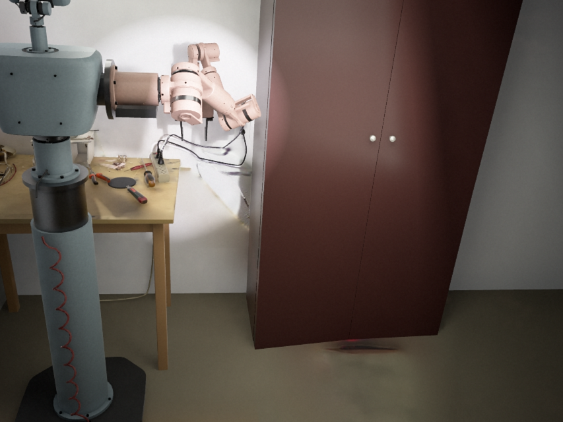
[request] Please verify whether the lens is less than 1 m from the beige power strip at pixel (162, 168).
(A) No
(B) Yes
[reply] A
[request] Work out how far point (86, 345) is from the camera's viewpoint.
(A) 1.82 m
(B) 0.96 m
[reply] A
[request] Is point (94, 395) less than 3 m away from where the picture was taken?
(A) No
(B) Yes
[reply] B
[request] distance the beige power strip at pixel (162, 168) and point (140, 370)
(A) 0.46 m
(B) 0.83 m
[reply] B
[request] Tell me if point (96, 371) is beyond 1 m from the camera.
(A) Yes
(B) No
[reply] A
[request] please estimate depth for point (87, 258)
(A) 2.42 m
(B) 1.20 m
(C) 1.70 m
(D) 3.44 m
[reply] C
